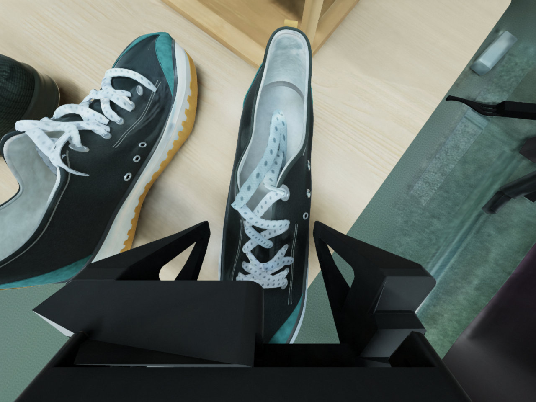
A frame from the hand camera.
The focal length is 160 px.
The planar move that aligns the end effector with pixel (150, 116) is 10.1 centimetres left and 8.3 centimetres up.
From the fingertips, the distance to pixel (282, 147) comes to 6.8 centimetres.
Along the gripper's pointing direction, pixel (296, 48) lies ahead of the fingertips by 3.6 centimetres.
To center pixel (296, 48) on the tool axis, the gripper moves 2.5 centimetres right and 12.4 centimetres up.
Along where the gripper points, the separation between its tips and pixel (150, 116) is 5.5 centimetres.
